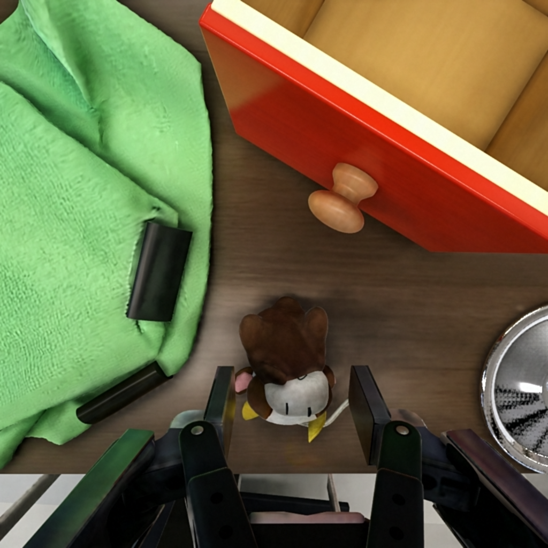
Tell me the distance between the spot at (519, 51) and the spot at (158, 453). (in millimetres)
Answer: It comes to 230 millimeters.
Measure the spot at (93, 540) to the spot at (235, 31), straight line. (in millimetres)
Answer: Close to 133 millimeters.
Work out which of the spot at (235, 31) and the spot at (177, 323) is closer to the camera.
Answer: It looks like the spot at (235, 31) is nearer.
Checking: how far is the spot at (519, 51) from my camera right now (millimetres)?
Answer: Estimated at 164 millimeters.
Give an estimate of the distance between the spot at (177, 323) and the spot at (451, 249). (in millimetres)
Answer: 137 millimeters
